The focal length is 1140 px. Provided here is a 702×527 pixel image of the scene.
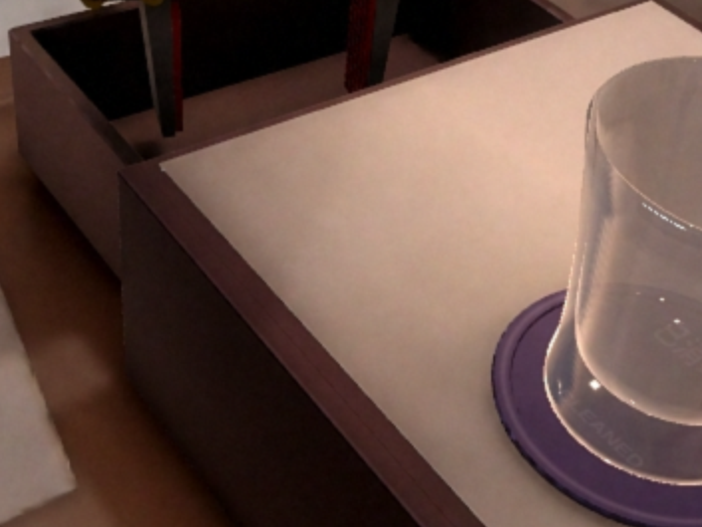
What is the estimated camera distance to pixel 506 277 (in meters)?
0.341

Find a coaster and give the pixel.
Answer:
(617, 500)

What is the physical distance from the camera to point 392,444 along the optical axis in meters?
0.291

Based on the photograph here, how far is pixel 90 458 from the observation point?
1.304 ft

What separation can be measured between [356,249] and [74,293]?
158 mm

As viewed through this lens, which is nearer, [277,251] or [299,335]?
[299,335]

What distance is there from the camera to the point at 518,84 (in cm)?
42.2

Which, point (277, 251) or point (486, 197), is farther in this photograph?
point (486, 197)

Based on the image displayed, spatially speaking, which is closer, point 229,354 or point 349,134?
point 229,354

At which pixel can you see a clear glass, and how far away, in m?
[681, 345], 0.251 m

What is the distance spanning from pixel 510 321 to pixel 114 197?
0.171 m

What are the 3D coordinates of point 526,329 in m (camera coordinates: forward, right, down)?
(0.321, 0.050, 0.019)

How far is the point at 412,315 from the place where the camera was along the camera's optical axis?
0.325 m

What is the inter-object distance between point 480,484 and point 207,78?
30.6cm

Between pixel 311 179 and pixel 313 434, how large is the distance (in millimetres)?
95

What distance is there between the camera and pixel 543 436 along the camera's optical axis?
293 millimetres

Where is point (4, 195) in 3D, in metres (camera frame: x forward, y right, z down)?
(0.497, -0.148, -0.029)

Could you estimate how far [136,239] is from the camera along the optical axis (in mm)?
369

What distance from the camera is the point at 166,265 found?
355mm
